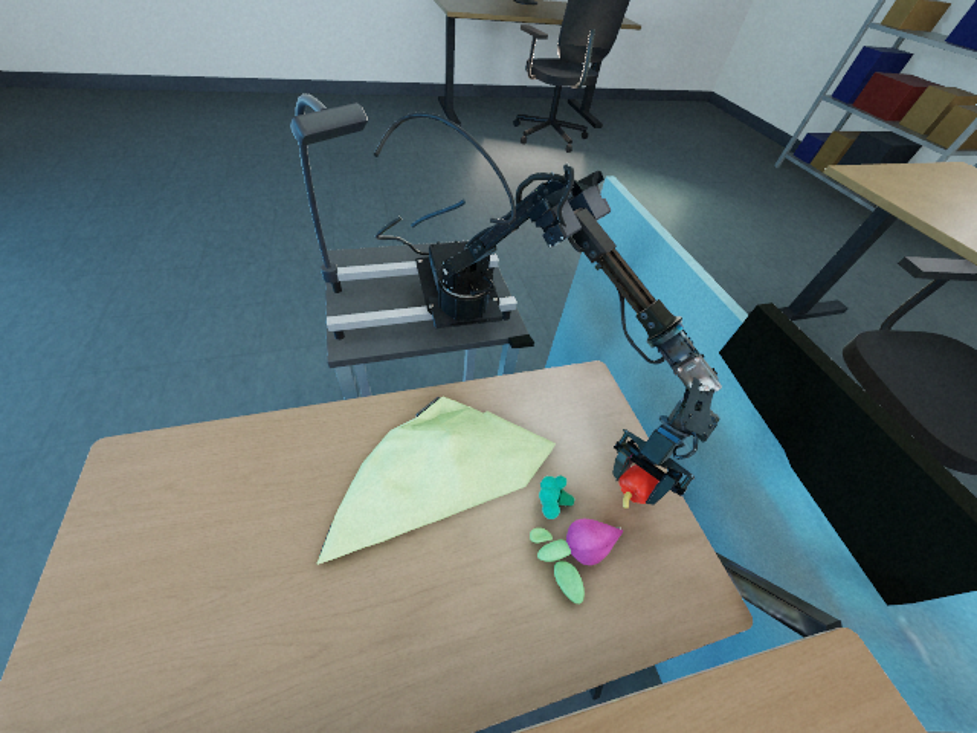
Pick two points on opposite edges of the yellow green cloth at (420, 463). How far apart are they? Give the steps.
Actual size ≈ 15.1 cm
Endpoints: (405, 423), (442, 519)
Apparent size = √((442 - 405)² + (519 - 423)²) = 103 px
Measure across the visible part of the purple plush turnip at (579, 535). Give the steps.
Actual size ≈ 5.0 cm
Endpoints: (578, 561), (581, 519)
Apparent size = √((581 - 578)² + (561 - 519)²) = 42 px
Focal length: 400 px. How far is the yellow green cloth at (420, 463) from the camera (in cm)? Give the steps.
Depth = focal length × actual size / apparent size = 400 × 15.1 / 103 = 58.6 cm
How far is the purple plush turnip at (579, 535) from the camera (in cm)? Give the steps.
Depth = focal length × actual size / apparent size = 400 × 5.0 / 42 = 47.6 cm
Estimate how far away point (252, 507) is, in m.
0.516
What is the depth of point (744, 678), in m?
0.361
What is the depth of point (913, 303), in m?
1.259
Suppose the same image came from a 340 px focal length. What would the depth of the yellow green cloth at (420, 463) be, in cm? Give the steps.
Depth = focal length × actual size / apparent size = 340 × 15.1 / 103 = 49.8 cm
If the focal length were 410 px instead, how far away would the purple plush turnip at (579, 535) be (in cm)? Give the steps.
Depth = focal length × actual size / apparent size = 410 × 5.0 / 42 = 48.8 cm
